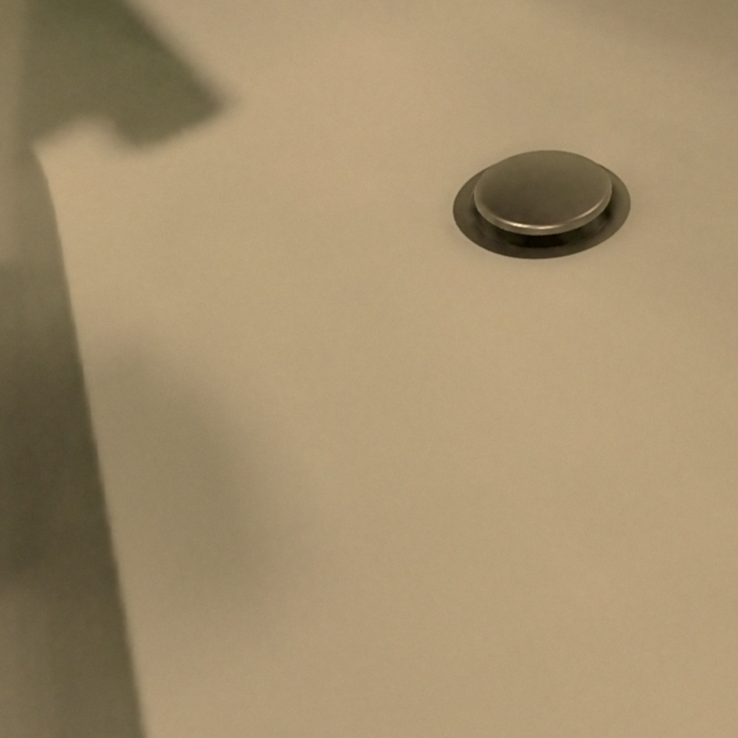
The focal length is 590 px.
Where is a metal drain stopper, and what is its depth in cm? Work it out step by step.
Pixel: (572, 220)
Edge pixels: (453, 205), (630, 205)
Apparent span = 630 − 453 = 177 px
Physical span ≈ 6.3 cm
Distance from the camera = focal length × physical span / apparent span = 590 × 6.3 / 177 = 21.0 cm
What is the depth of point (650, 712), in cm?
10.1
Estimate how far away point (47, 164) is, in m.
0.289
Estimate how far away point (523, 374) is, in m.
0.161
